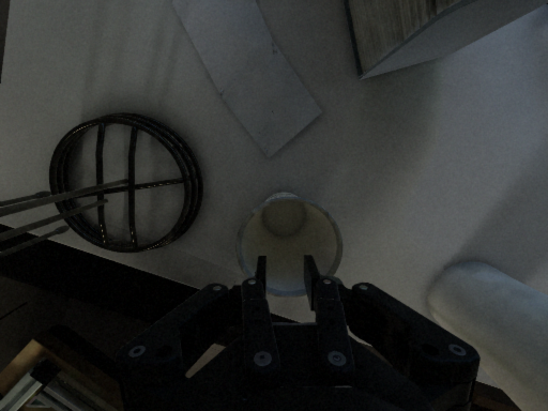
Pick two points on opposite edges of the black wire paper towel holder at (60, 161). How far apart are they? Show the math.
True span ≈ 14.6 cm
Edge pixels: (97, 117), (102, 248)
Apparent span = sqrt((102 - 97)^2 + (248 - 117)^2) = 131 px
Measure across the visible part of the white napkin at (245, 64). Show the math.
True span ≈ 7.9 cm
Edge pixels: (214, 83), (276, 46)
Apparent span = sqrt((276 - 214)^2 + (83 - 46)^2) = 72 px
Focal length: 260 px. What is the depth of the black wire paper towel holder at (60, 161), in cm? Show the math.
Depth = focal length * true span / apparent span = 260 * 14.6 / 131 = 29.0 cm
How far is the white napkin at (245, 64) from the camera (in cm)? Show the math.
Depth = focal length * true span / apparent span = 260 * 7.9 / 72 = 28.5 cm
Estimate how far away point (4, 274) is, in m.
1.298
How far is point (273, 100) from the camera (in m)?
0.291
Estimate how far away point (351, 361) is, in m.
0.086
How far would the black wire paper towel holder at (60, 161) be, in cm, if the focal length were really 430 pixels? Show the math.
Depth = focal length * true span / apparent span = 430 * 14.6 / 131 = 47.9 cm
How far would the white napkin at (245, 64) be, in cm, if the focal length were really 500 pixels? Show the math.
Depth = focal length * true span / apparent span = 500 * 7.9 / 72 = 54.9 cm
